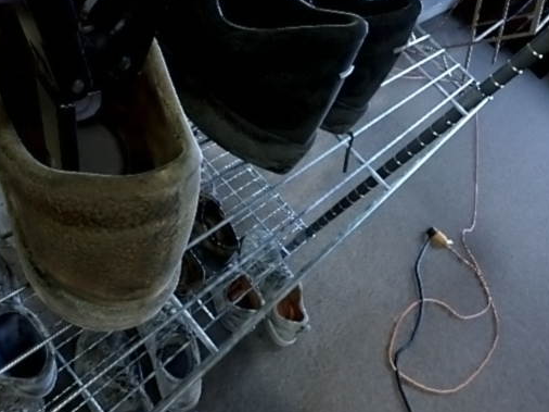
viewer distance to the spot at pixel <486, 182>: 1.817 m
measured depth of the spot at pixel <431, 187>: 1.582 m
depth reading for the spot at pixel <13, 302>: 0.459 m
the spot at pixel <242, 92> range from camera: 0.271 m
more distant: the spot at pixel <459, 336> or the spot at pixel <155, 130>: the spot at pixel <459, 336>
